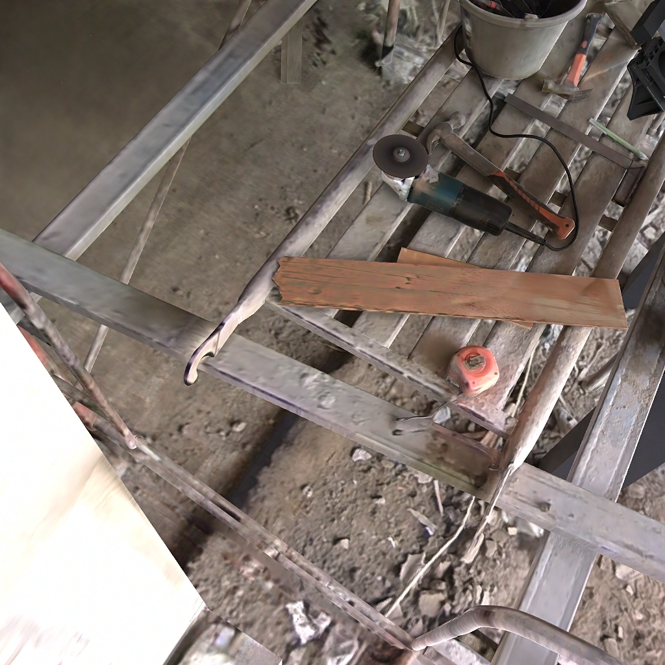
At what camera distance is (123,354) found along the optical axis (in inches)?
83.44

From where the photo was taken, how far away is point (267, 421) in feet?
6.687

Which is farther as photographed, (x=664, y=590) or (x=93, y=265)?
(x=93, y=265)

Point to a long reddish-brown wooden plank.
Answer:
[407, 297]

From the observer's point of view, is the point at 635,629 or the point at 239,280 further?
the point at 239,280

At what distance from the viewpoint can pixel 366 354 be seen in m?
1.139

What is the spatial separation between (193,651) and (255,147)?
5.490 feet

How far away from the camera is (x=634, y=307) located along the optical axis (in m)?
2.305

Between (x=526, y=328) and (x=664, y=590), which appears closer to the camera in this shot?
(x=526, y=328)

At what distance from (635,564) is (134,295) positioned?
2.958 feet

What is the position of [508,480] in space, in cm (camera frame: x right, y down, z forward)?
(27.0, 22.6, 108.6)

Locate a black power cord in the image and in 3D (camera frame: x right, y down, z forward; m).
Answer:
(573, 188), at (0.447, -0.267, 1.318)

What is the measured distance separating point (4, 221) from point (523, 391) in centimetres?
173.0

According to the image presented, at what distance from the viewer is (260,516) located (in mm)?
1887

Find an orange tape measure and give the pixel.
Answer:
(466, 372)

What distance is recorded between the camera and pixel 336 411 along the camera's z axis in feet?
3.715

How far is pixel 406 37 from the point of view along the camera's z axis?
289.9 centimetres

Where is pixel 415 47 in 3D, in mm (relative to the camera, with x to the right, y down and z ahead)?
(333, -1146, 2854)

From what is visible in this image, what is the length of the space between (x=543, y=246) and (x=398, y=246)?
3.658 feet

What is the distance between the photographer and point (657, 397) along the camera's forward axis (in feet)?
4.376
